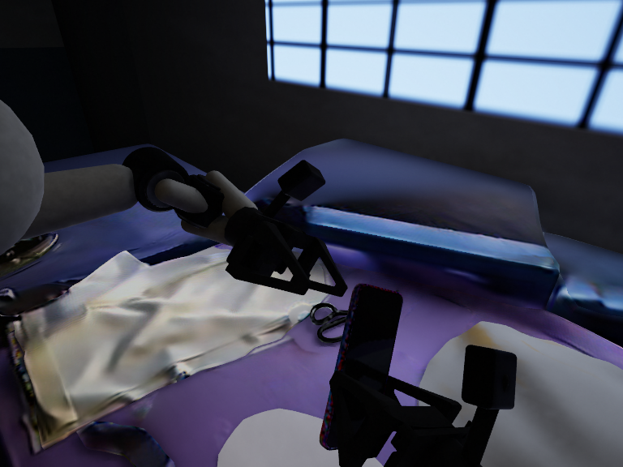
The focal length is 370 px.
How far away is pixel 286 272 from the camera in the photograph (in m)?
0.814

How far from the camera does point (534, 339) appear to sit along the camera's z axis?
23.64 inches

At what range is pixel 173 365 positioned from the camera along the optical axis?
0.582 metres

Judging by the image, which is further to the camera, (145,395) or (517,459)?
(145,395)

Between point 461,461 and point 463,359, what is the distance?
355mm

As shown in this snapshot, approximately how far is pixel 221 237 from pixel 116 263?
1.606ft

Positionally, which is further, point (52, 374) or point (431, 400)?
point (52, 374)

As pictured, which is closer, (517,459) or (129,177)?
(129,177)

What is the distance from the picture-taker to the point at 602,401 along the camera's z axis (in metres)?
0.477

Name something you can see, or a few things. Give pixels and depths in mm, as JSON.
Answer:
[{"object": "black phone", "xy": [367, 366], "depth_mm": 371}, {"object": "grey fabric strip", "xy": [103, 437], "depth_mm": 479}]

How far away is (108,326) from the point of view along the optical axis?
25.03 inches

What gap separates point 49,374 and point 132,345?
0.114 metres

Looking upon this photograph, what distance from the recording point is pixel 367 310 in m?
0.369

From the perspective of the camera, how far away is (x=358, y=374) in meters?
0.363

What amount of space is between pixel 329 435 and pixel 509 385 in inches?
6.50

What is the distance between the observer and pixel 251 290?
0.752 meters

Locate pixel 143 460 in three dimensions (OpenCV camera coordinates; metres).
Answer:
(-0.210, 0.284, 0.458)

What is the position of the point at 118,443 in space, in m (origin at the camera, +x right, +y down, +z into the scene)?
(-0.249, 0.271, 0.473)
